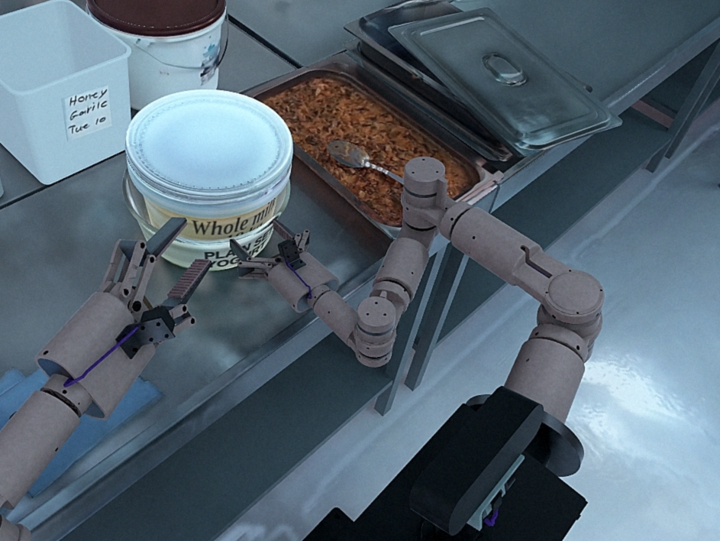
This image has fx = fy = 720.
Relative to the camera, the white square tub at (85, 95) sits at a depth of 4.4 feet.
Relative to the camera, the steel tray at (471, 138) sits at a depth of 5.3 feet.
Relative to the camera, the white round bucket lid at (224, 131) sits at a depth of 4.2 feet.
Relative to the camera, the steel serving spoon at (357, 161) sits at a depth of 5.0 feet.
